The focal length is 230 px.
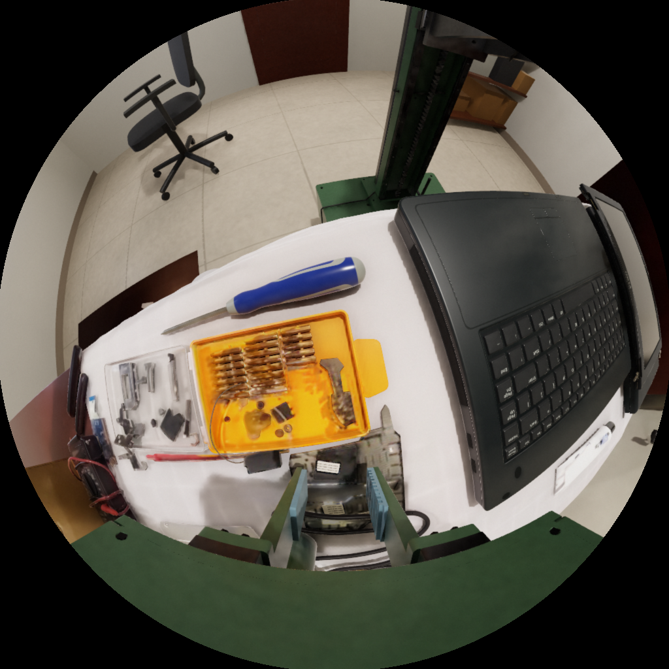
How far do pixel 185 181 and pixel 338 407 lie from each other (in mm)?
1676

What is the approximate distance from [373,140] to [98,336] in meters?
2.109

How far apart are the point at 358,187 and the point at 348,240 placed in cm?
74.0

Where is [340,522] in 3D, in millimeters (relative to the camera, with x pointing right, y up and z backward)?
(5, -152, -145)

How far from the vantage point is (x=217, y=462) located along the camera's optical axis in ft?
0.508

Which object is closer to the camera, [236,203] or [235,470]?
[235,470]

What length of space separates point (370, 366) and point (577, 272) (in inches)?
10.06

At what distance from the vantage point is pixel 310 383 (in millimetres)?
161

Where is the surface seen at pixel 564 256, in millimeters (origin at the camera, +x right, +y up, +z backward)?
(240, 82, -148)

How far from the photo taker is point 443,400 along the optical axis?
161 millimetres

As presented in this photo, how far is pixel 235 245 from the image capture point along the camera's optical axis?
3.199ft

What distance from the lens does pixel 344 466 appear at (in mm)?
148

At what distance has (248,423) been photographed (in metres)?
0.155

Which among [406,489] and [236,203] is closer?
[406,489]

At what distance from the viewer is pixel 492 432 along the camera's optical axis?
0.133 m

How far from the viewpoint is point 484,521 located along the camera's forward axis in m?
0.143

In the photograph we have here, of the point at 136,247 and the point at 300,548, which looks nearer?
the point at 300,548
